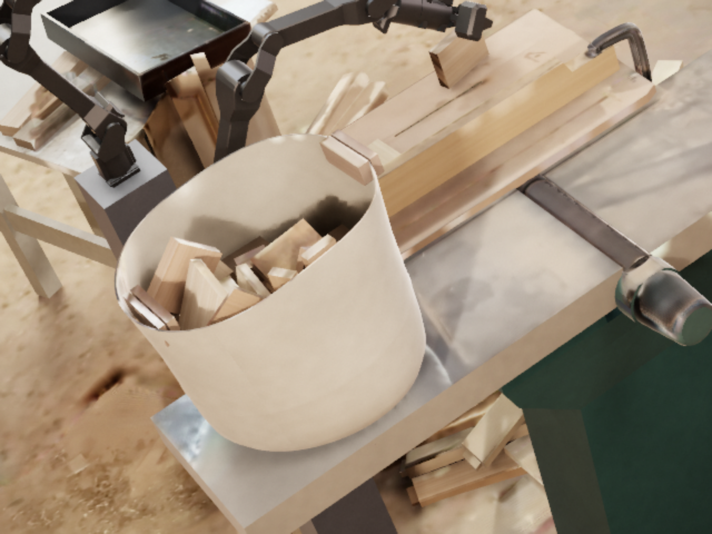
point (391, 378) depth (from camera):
10 feet
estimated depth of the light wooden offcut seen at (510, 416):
13 feet
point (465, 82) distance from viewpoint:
12 feet
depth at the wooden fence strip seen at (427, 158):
11 feet
